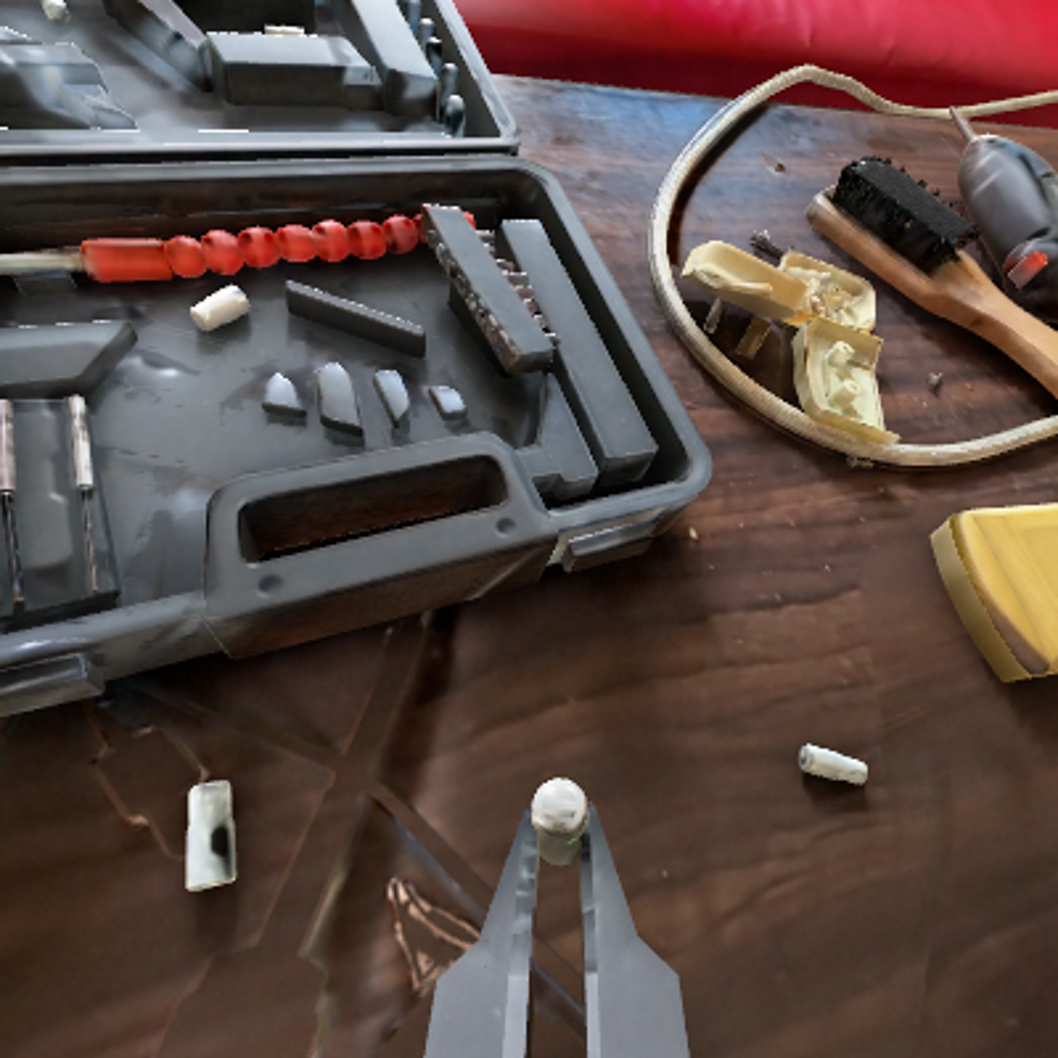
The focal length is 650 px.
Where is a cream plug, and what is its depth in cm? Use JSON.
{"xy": [760, 279], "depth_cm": 26.0}
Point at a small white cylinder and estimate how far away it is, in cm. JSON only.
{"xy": [207, 831], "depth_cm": 15.0}
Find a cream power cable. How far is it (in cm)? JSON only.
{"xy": [982, 445], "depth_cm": 28.2}
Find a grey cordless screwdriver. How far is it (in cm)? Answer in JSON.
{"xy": [1017, 178], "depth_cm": 35.1}
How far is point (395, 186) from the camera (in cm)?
25.1
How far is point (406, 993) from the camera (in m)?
0.15
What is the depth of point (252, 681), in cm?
17.8
